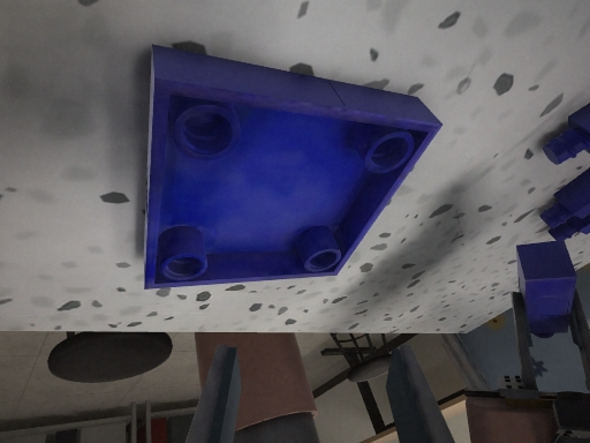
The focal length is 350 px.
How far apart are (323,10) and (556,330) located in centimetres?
31.6

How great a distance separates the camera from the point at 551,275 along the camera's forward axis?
0.24m

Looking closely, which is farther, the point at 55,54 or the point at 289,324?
the point at 289,324

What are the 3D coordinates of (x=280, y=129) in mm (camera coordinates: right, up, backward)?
(-9, 56, -213)

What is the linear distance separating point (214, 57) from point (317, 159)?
9.4 cm

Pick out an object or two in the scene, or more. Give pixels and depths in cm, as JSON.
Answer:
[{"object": "blue square tabletop", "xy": [275, 172], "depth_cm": 23.9}, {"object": "blue leg", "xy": [545, 279], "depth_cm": 24.5}]

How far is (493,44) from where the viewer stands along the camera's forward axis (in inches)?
8.58

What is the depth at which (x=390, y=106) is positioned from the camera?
0.674 ft

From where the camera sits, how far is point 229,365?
0.11 metres

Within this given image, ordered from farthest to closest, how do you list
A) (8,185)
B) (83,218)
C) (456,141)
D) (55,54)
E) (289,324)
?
(289,324) → (456,141) → (83,218) → (8,185) → (55,54)

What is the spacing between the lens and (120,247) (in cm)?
26.1

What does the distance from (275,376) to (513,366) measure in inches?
20.92

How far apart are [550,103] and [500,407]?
0.794 ft

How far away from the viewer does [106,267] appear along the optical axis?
273 mm

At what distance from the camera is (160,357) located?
1.10m

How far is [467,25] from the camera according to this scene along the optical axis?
0.666 ft

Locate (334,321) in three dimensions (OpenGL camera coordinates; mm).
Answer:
(56, -141, -497)

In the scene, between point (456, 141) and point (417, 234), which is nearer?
point (456, 141)
